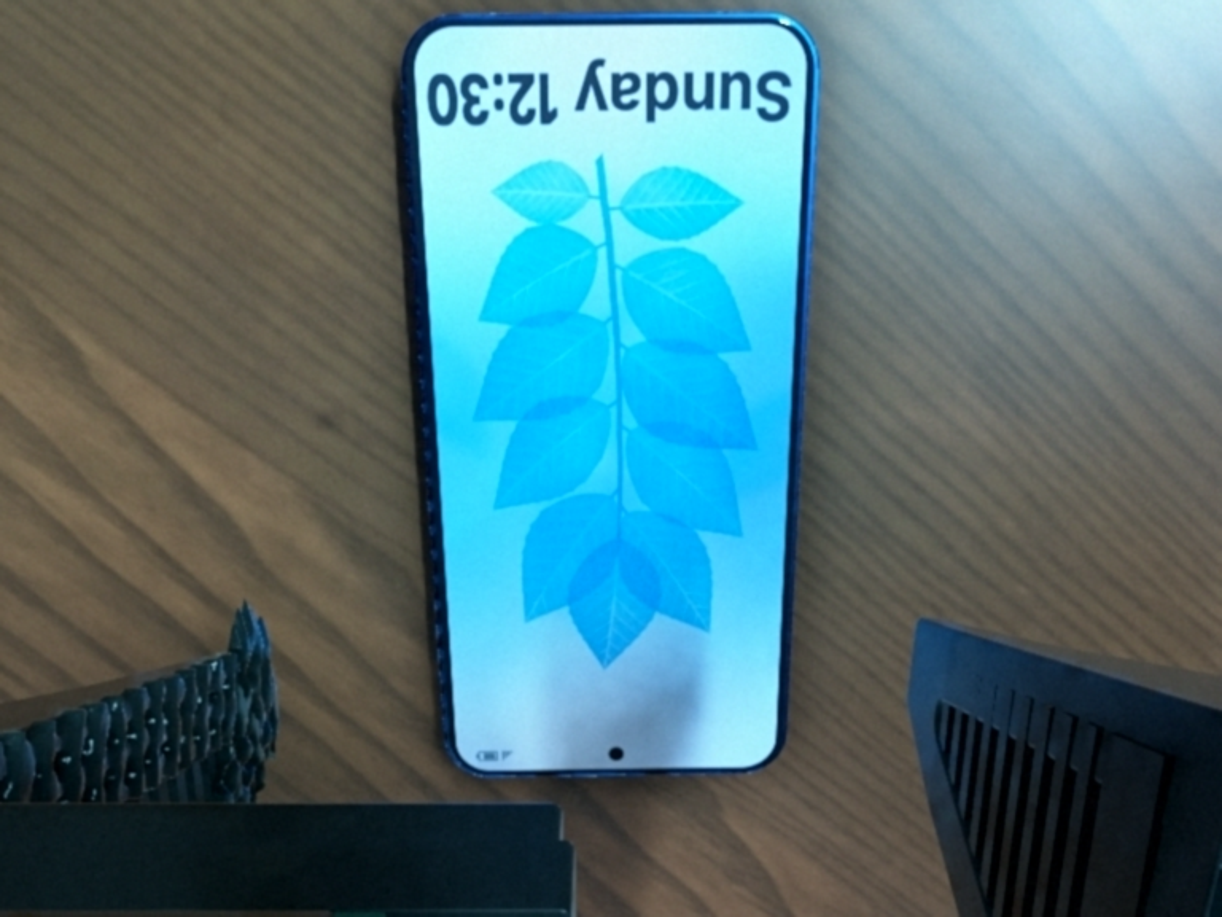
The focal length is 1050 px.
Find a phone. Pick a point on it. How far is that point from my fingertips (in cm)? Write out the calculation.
Where the fingertips would meet: pixel (585, 677), depth ≈ 15.3 cm
Phone: pixel (579, 521), depth ≈ 21.6 cm
Ahead = object depth - fingertip depth = 21.6 - 15.3 = 6.3 cm
Right of the fingertips ≈ -0.3 cm
Down from the fingertips ≈ -1.9 cm
Straight-line distance = sqrt(ahead^2 + right^2 + down^2) = sqrt(6.3^2 + (-0.3)^2 + (-1.9)^2) = 6.6 cm
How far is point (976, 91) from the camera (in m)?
0.198
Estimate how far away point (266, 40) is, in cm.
19.7
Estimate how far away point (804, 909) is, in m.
0.256
